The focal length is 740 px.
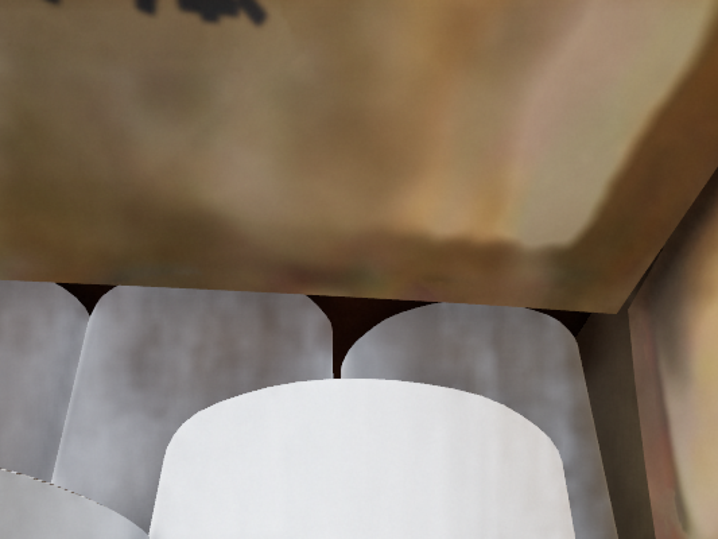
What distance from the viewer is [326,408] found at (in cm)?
6.3

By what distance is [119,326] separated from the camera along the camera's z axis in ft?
0.37

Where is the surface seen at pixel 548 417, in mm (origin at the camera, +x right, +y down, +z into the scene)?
(27, 21, 105)

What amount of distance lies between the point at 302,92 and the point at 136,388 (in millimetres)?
54

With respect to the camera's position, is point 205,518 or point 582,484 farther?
point 582,484

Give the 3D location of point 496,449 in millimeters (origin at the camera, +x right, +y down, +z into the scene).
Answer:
(12, 15, 64)

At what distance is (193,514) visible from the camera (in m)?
0.06

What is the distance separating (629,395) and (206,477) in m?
0.08

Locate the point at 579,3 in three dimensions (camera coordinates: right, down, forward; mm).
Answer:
(19, -23, 63)

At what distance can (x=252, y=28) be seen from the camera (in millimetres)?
64

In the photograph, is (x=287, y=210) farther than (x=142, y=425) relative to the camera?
No

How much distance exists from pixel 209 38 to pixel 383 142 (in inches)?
0.73

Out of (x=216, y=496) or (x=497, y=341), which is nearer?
(x=216, y=496)

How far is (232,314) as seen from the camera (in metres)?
0.11

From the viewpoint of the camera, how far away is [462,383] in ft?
0.35

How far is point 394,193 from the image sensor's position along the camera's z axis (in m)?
0.07

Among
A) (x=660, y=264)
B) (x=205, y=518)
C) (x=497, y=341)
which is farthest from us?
(x=497, y=341)

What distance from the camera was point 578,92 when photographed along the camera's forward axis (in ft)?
0.22

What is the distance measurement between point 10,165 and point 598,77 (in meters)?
0.06

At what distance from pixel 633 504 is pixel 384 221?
0.07 meters

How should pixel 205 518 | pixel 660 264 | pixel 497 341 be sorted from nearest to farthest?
pixel 205 518
pixel 660 264
pixel 497 341

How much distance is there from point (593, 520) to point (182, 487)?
2.35 inches

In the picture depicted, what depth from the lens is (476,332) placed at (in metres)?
0.11
